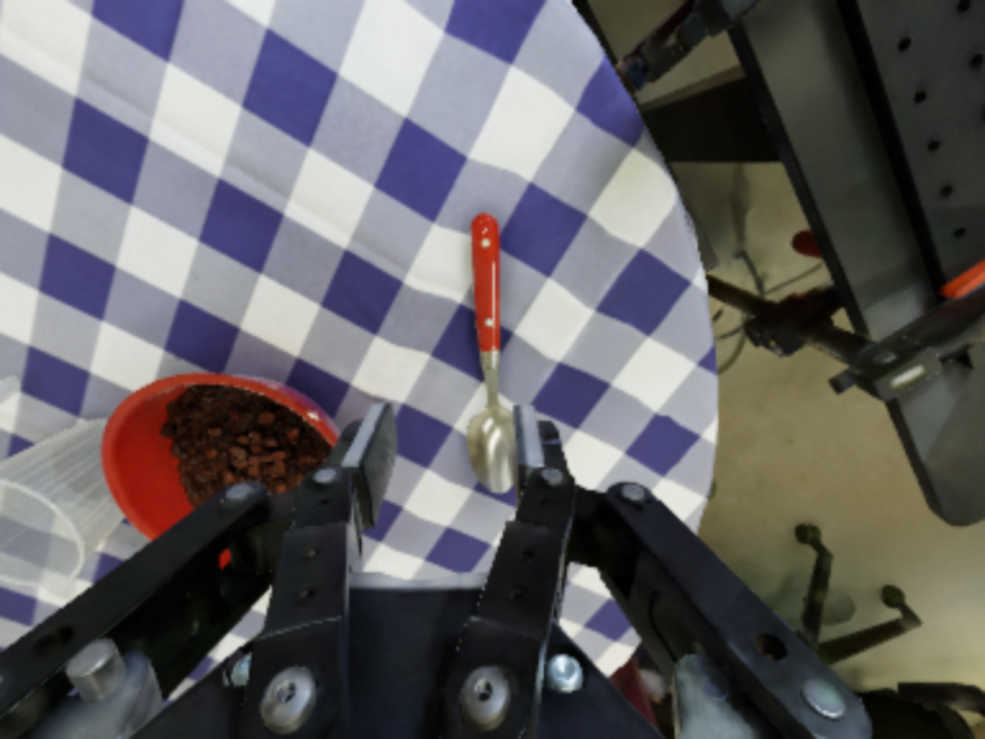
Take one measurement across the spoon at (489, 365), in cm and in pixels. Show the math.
Real size ≈ 19.2 cm
Opposite edges: (489, 215), (489, 492)
Size in the image = 492 - 215 = 277 px
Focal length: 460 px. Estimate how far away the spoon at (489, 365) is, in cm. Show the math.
Depth = focal length * real size / size in the image = 460 * 19.2 / 277 = 31.9 cm
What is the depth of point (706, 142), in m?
0.52
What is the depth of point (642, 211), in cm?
28.2
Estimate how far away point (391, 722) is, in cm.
6.5
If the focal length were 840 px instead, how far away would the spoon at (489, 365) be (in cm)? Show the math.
Depth = focal length * real size / size in the image = 840 * 19.2 / 277 = 58.2 cm
